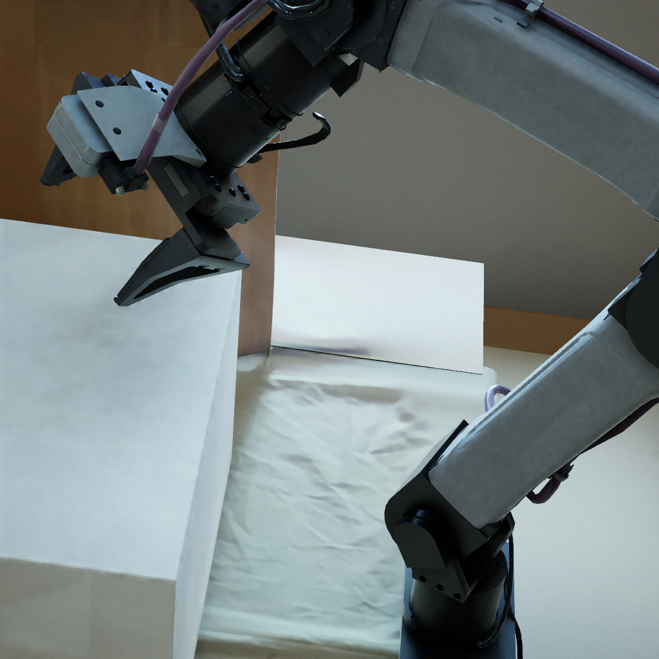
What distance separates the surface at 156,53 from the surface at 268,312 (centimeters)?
29.3cm
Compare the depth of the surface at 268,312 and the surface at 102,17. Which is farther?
the surface at 268,312
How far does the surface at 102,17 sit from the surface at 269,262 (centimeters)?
29.3cm
